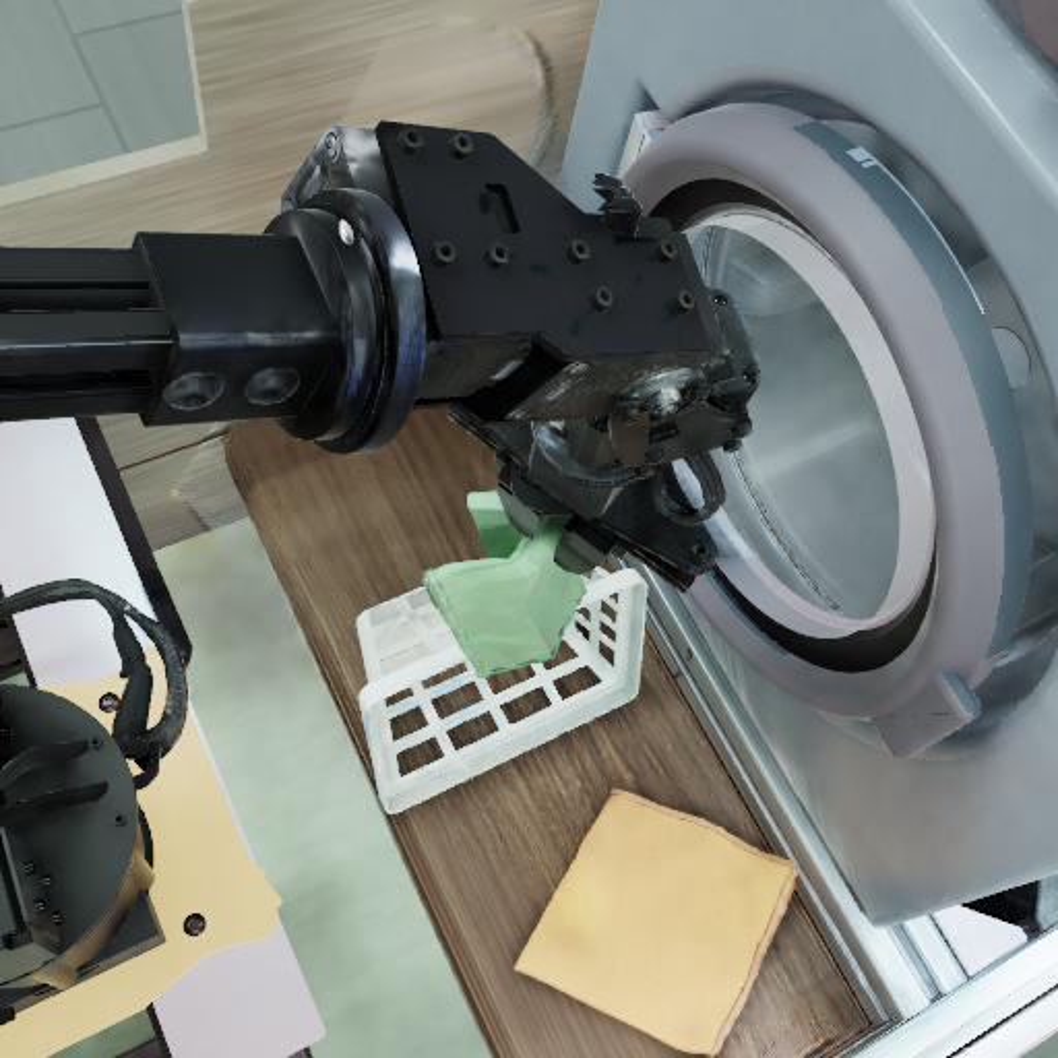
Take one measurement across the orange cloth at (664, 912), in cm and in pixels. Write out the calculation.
Actual span: about 10.4 cm
Endpoints: (614, 1016), (708, 822)
Apparent span = sqrt((708 - 614)^2 + (1016 - 822)^2) = 216 px
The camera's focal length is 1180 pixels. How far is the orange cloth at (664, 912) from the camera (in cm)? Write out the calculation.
Depth = focal length * actual span / apparent span = 1180 * 10.4 / 216 = 56.8 cm
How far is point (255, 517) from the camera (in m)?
0.654
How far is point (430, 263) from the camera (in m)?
0.217
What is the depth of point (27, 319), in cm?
17.9
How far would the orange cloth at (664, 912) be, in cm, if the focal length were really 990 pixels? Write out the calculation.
Depth = focal length * actual span / apparent span = 990 * 10.4 / 216 = 47.7 cm
